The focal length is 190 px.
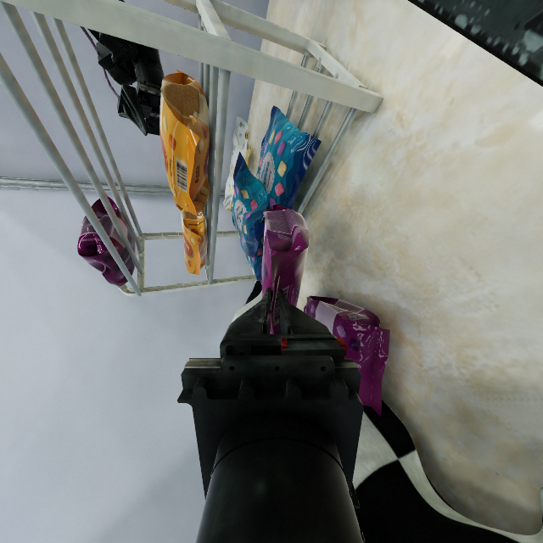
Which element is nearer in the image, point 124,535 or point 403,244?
point 403,244

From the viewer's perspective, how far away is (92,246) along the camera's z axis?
344 mm

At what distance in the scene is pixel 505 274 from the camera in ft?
0.52

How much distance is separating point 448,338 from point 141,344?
0.73 m

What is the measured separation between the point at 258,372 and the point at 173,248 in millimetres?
816

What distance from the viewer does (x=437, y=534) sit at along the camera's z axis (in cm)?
15.5

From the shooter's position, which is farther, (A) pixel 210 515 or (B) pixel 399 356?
(B) pixel 399 356

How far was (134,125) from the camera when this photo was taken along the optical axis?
657mm

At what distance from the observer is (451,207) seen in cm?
18.7

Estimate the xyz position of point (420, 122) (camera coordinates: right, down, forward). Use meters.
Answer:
(0.157, -0.157, 0.203)

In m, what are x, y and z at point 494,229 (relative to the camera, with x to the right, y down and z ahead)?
(0.188, -0.035, 0.163)

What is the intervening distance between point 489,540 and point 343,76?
1.530ft

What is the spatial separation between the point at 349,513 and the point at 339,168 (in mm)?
360

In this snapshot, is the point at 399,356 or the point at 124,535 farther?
the point at 124,535

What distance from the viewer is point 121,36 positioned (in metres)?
0.14

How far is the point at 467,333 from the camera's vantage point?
0.612ft

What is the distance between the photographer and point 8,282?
577mm

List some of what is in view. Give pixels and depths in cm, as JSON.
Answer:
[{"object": "blue candy bag", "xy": [243, 204], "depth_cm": 43.5}, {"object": "orange candy bag", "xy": [179, 148], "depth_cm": 23.6}]
